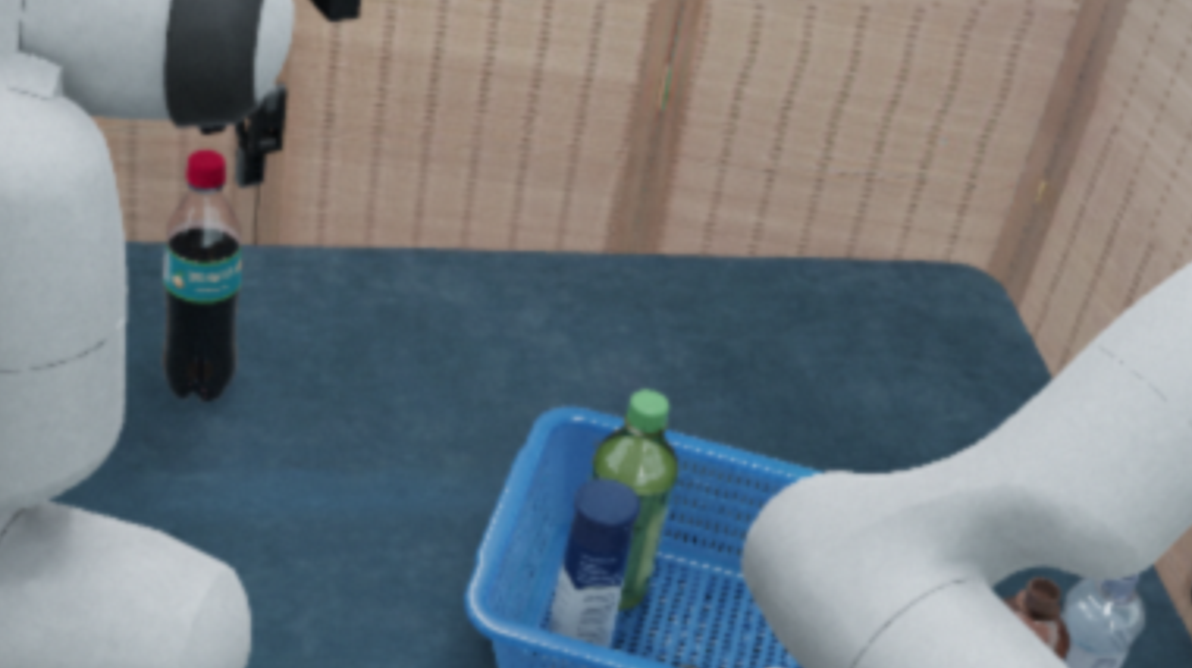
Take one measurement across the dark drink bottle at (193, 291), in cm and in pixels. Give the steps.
Real size ≈ 5.9 cm
Opposite edges: (166, 291), (238, 291)
Apparent size = 238 − 166 = 72 px
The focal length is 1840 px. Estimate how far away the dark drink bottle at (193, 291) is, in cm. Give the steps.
Distance from the camera = focal length × real size ÷ apparent size = 1840 × 5.9 ÷ 72 = 150.8 cm
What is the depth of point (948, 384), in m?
1.819
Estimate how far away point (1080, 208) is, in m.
2.358
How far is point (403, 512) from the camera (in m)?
1.555
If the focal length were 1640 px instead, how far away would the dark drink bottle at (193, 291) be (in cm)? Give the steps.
Distance from the camera = focal length × real size ÷ apparent size = 1640 × 5.9 ÷ 72 = 134.4 cm
